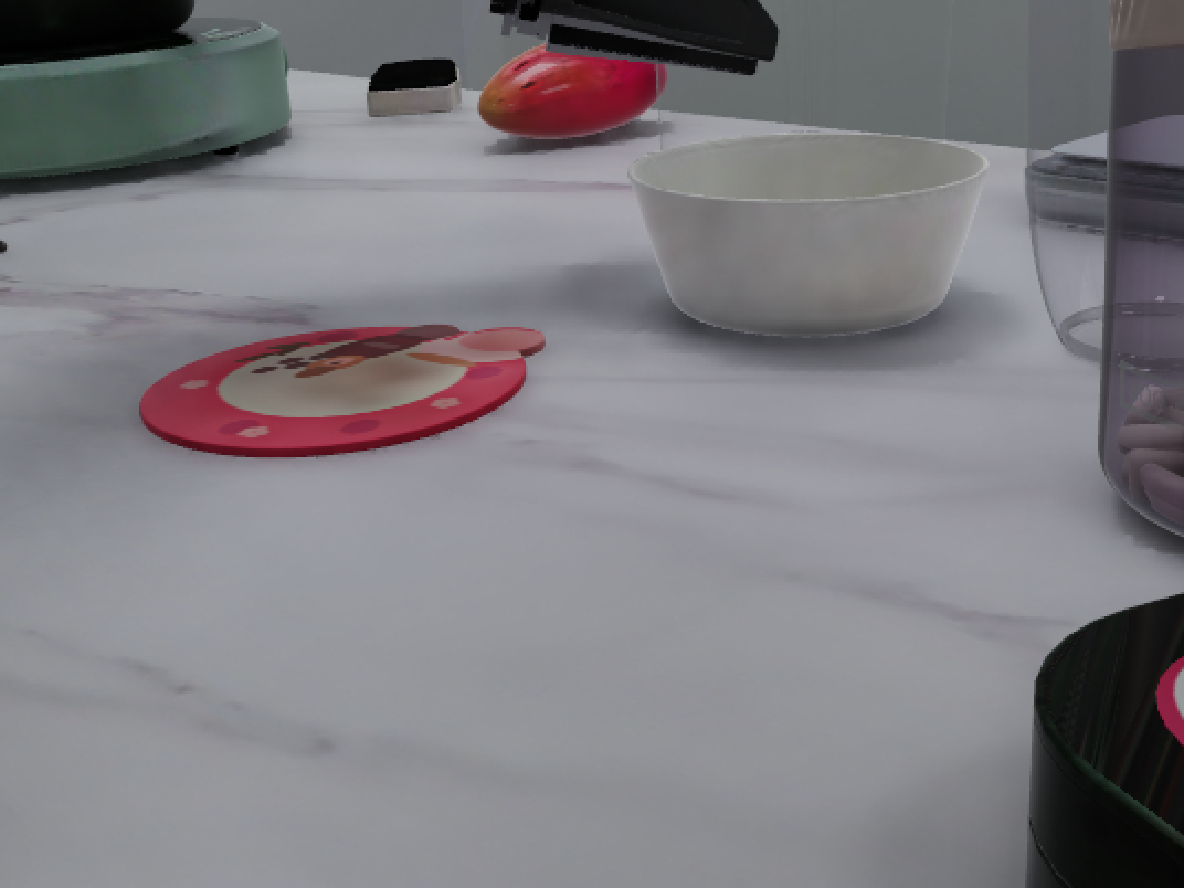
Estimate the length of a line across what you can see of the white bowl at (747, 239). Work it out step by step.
Real size ≈ 10.0 cm
Edges: (647, 234), (966, 234)
Size in pixels = 966 - 647 = 319 px
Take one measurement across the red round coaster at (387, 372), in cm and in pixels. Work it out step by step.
Real size ≈ 11.4 cm
Edges: (139, 411), (527, 372)
Size in pixels = √((527 - 139)² + (411 - 372)²) = 390 px
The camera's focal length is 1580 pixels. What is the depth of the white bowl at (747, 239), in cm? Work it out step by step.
Distance from the camera = focal length × real size / size in pixels = 1580 × 10.0 / 319 = 49.5 cm
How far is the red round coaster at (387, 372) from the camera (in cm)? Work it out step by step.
Distance from the camera = focal length × real size / size in pixels = 1580 × 11.4 / 390 = 46.2 cm
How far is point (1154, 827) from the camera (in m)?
0.185
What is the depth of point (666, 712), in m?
0.285
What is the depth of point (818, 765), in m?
0.265
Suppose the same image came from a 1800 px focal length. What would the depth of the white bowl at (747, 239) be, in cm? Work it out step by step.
Distance from the camera = focal length × real size / size in pixels = 1800 × 10.0 / 319 = 56.4 cm
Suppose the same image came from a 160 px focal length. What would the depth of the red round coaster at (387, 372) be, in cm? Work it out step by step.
Distance from the camera = focal length × real size / size in pixels = 160 × 11.4 / 390 = 4.7 cm
